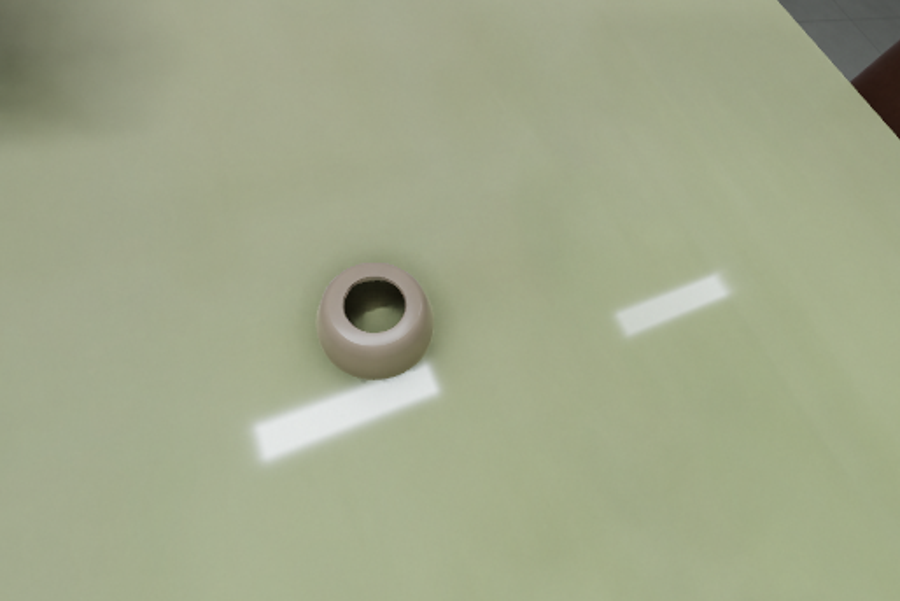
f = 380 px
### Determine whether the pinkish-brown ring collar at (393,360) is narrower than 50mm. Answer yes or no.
Yes

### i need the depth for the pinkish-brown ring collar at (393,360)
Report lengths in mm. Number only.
114

